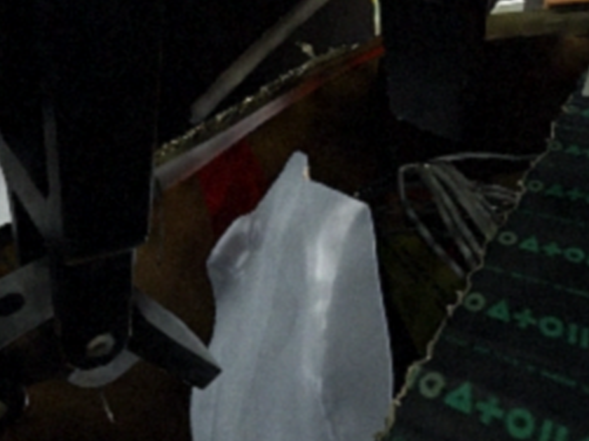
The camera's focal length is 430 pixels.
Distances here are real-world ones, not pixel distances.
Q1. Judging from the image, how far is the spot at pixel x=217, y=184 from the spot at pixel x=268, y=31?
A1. 19.7 centimetres

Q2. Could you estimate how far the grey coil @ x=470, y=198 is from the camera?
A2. 22.3 centimetres

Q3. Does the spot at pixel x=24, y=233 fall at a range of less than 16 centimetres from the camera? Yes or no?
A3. yes

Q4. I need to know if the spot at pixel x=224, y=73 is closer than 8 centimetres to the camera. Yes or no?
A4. yes

